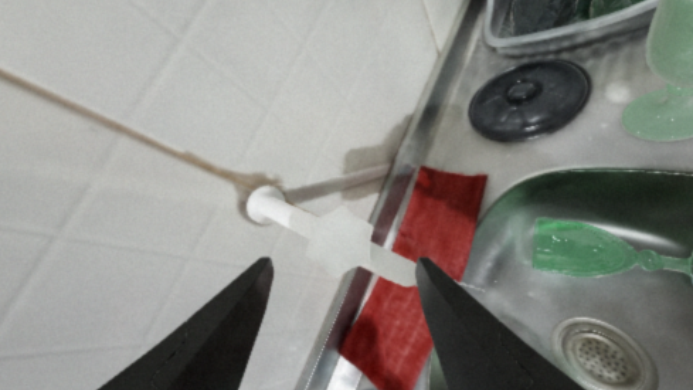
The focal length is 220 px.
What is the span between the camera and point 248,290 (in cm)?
7.4

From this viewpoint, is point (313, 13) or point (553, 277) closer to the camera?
point (313, 13)

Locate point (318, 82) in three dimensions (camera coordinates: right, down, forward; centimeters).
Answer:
(-3.0, -11.7, 23.2)

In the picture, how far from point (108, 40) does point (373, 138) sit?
0.842ft

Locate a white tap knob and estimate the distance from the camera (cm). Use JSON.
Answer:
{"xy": [333, 243], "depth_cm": 8.7}

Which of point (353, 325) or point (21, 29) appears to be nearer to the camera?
point (21, 29)

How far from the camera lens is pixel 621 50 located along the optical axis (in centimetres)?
28.7

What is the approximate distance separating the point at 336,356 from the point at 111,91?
38.1 cm

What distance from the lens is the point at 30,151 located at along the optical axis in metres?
0.117

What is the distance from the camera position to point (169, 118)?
0.504ft

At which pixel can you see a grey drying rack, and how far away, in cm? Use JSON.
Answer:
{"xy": [621, 19], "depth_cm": 26.8}

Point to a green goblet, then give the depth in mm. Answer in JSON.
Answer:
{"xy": [587, 250], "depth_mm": 271}

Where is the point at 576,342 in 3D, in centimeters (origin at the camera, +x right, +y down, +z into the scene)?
(31.7, 20.5, 30.0)

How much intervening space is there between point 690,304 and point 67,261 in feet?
1.952

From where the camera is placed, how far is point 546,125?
294mm

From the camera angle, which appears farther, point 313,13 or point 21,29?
point 313,13

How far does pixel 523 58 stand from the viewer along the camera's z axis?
361mm

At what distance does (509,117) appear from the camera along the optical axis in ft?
1.053

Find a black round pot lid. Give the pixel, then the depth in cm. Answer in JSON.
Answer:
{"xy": [530, 104], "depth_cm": 30.8}

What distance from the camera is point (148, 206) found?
155 mm

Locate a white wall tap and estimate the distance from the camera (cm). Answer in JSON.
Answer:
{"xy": [272, 209], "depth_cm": 18.9}

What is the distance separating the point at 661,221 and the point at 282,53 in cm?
49.0
